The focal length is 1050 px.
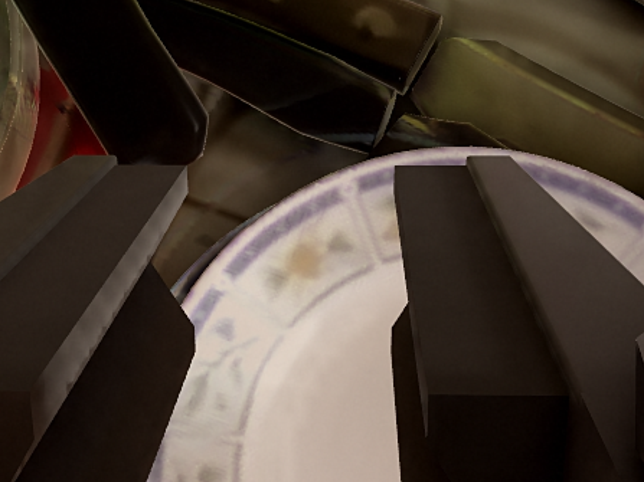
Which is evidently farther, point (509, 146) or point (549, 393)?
point (509, 146)

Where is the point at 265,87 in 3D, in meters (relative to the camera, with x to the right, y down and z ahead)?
(-0.018, -0.050, 0.343)

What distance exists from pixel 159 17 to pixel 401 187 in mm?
265

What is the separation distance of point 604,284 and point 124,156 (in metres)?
0.217

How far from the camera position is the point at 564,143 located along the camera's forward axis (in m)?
0.350

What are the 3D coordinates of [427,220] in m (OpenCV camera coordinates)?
(0.009, -0.002, 0.088)

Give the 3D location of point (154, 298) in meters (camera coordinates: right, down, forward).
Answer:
(-0.017, 0.006, 0.108)

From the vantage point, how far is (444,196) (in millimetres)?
96

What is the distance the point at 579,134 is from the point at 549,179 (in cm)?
4.9

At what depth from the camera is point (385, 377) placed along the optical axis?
0.320 metres

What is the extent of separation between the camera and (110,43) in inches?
10.63

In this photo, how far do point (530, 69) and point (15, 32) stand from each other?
0.562ft

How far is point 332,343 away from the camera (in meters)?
0.322

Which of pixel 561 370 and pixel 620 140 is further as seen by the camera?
pixel 620 140

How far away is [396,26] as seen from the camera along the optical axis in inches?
13.98

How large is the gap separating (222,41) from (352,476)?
146 millimetres

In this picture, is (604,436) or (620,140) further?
(620,140)

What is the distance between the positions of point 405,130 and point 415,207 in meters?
0.248

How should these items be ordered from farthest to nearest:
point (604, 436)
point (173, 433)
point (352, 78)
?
point (352, 78), point (173, 433), point (604, 436)

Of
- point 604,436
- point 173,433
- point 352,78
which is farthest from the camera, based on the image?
point 352,78

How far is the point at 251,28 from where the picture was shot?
34.4 cm

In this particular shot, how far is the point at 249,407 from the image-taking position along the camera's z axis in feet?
1.041

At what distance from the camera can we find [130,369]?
0.093 m
